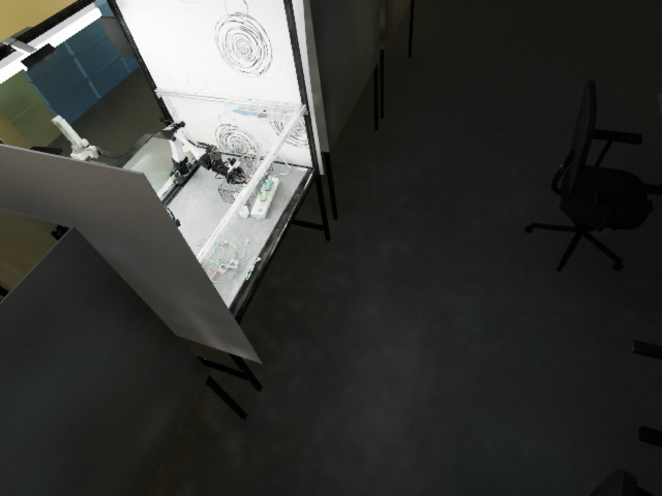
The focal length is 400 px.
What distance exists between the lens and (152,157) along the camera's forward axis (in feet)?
8.735

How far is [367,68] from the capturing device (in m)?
3.039

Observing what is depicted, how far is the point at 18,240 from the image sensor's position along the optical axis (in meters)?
1.212

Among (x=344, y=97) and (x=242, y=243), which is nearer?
(x=242, y=243)

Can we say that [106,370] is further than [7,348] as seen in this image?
Yes

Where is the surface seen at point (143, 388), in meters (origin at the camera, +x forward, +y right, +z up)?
(1.359, -0.645, -0.482)

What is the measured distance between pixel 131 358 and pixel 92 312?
10.06 inches

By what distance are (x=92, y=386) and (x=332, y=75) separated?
2031mm

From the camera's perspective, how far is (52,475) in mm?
1081

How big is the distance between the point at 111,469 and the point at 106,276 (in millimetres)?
679

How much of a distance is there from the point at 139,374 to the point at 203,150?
1273 mm

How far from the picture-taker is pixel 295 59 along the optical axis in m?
1.941

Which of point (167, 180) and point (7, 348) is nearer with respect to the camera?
point (7, 348)

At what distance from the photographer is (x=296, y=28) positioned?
6.051 ft

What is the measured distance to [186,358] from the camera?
5.144ft

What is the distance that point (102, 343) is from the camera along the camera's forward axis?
115.0 centimetres

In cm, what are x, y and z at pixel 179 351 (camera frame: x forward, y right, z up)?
(151.3, -58.0, -39.8)
